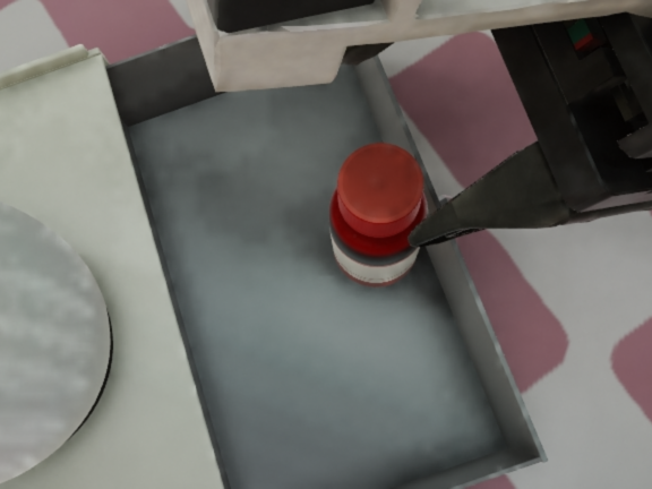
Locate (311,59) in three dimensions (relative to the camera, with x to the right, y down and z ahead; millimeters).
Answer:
(-3, -34, 118)

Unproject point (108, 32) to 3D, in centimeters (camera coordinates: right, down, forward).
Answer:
(-13.2, -12.8, 38.0)

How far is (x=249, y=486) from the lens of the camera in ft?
1.004

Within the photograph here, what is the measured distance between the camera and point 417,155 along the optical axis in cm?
28.1

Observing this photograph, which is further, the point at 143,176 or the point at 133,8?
the point at 133,8

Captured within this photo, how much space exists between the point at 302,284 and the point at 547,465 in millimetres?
145

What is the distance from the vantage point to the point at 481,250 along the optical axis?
335 mm

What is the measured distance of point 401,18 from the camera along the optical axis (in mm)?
111

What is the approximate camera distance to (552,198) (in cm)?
14.4

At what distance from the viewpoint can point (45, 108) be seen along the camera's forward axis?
29.3cm

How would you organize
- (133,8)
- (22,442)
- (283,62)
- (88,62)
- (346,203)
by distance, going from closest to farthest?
(283,62), (22,442), (346,203), (88,62), (133,8)

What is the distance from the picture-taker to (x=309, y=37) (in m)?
0.111

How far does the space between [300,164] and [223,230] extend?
55 millimetres

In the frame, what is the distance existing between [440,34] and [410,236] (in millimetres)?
100

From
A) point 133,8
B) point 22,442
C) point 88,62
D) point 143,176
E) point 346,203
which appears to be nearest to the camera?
point 22,442

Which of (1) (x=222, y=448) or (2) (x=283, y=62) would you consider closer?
(2) (x=283, y=62)

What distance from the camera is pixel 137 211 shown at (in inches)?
10.94

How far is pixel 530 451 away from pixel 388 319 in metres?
0.092

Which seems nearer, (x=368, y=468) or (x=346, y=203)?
(x=346, y=203)

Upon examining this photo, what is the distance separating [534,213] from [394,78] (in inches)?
9.05

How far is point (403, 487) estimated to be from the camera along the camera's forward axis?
291 mm

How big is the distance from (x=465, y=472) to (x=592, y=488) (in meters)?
0.075

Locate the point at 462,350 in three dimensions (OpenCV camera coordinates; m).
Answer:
(0.067, 0.052, 0.317)
